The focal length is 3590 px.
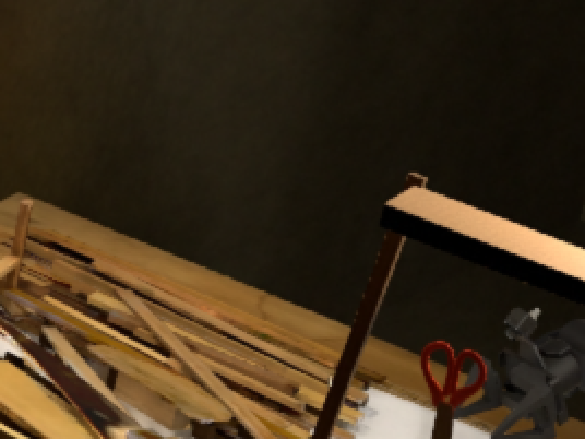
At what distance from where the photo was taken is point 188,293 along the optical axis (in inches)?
178.07

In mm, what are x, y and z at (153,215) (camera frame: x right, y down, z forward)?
(-223, -7, 5774)

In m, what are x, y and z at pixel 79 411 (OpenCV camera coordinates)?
(-0.244, 0.220, 4.112)

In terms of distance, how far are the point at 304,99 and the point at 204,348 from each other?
174.2 cm

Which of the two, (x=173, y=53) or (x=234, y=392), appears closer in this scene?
(x=234, y=392)

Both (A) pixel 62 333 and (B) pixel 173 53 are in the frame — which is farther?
(B) pixel 173 53

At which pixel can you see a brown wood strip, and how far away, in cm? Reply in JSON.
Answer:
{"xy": [256, 370], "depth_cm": 433.0}

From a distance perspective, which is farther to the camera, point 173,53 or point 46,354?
point 173,53

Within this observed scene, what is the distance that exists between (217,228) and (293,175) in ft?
0.73

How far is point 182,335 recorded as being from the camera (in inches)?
173.22

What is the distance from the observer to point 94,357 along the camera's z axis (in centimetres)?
433.1

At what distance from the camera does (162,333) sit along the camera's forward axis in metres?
4.36

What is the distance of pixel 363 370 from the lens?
4.47 m

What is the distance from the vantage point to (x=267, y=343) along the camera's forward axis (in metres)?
4.42

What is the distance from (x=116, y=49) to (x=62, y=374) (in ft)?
4.46

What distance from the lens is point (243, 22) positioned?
5.78 meters

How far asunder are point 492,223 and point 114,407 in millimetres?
774

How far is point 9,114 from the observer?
529.1cm
